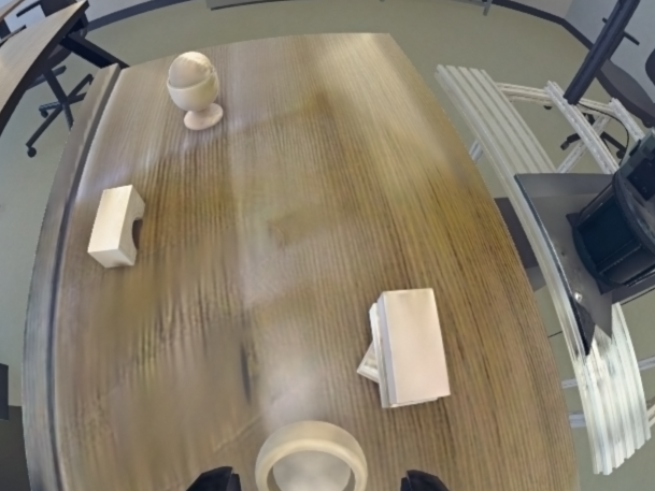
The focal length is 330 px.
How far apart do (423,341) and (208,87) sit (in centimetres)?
27.2

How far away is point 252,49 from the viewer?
38.8 centimetres

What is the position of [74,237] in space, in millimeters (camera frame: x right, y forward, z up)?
(-233, 244, 11)

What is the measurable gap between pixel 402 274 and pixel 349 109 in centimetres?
19.0

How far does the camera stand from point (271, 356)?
210mm

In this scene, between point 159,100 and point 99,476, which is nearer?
point 99,476

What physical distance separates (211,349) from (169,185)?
15.5 centimetres

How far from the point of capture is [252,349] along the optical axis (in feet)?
0.69

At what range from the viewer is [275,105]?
0.33 meters

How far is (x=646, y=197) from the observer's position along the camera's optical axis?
7.16 inches

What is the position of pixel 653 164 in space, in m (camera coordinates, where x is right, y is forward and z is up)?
(0.255, 0.165, 0.070)

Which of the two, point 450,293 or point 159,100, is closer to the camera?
point 450,293

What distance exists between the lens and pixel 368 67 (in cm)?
37.4

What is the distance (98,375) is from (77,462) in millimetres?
73

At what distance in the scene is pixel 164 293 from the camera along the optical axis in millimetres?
226

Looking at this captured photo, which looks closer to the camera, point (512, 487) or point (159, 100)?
point (512, 487)

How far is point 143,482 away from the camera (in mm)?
159

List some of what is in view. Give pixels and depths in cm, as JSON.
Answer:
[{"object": "egg cup", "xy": [203, 115], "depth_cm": 30.2}, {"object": "arch block", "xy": [112, 207], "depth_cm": 22.5}, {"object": "flat block", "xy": [422, 336], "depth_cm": 16.1}, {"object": "ring", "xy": [265, 463], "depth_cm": 9.6}]
